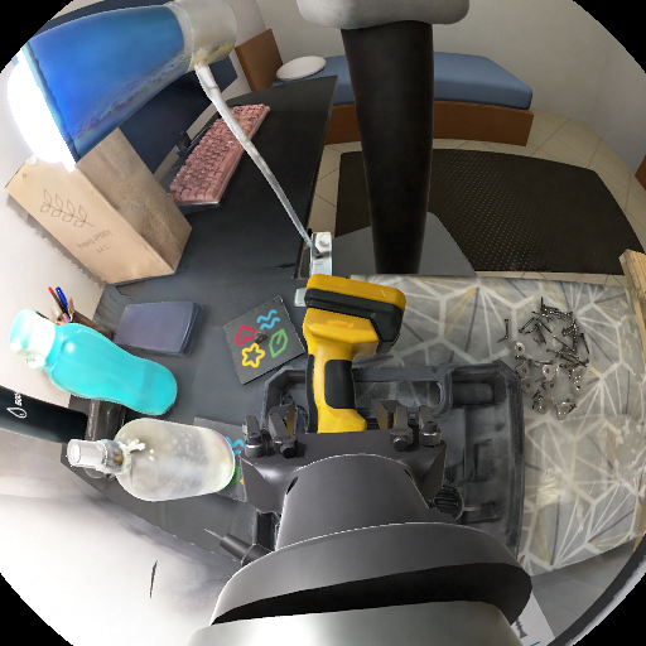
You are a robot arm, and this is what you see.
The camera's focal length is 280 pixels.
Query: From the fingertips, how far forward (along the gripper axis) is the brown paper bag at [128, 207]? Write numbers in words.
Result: Eighty-three millimetres.
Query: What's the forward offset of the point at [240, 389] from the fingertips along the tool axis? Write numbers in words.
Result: Ninety millimetres.
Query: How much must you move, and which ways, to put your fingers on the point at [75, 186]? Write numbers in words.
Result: Three hundred thirty-nine millimetres to the left; two hundred fifty millimetres up; eighteen millimetres forward.
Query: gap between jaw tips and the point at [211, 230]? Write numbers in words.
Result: Three hundred seventy-eight millimetres.
